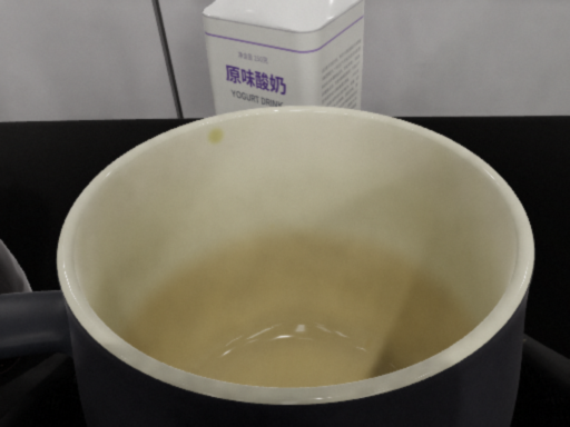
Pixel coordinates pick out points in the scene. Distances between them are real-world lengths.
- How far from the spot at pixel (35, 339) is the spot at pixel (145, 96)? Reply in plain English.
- approx 26.8 cm
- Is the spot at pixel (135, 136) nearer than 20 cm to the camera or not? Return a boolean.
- False
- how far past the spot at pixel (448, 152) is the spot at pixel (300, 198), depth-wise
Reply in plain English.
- By about 3.5 cm.
